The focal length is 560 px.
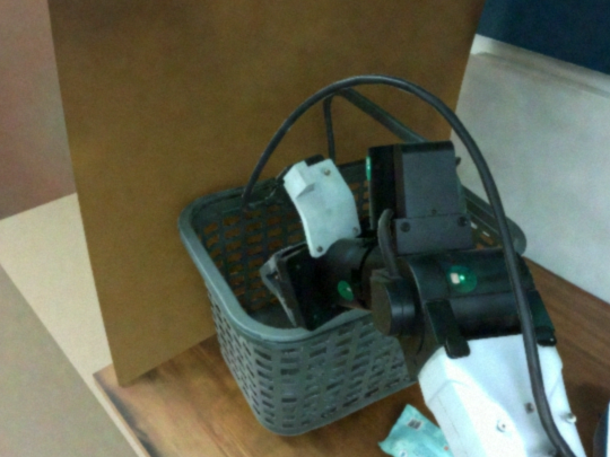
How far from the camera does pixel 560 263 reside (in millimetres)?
1109

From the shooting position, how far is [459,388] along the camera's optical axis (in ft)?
0.914

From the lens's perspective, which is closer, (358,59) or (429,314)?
(429,314)

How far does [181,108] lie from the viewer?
69.6cm

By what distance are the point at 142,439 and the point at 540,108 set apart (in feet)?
2.846

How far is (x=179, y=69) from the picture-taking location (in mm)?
660

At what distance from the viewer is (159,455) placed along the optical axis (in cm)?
77.6

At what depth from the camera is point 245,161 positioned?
82.6cm

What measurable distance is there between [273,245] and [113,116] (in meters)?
0.401

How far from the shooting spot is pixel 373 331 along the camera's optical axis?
944 mm

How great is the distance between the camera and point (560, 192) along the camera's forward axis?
1052 mm

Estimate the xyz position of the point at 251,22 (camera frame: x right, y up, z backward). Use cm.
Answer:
(-6.6, 25.6, -68.9)

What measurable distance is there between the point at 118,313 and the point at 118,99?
0.324m

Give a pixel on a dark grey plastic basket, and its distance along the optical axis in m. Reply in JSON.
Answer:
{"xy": [372, 362], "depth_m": 0.750}

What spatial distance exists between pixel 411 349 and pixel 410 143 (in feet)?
0.427

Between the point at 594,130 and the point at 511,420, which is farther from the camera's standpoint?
the point at 594,130

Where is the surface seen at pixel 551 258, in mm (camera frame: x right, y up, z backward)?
(490, -61, -1121)
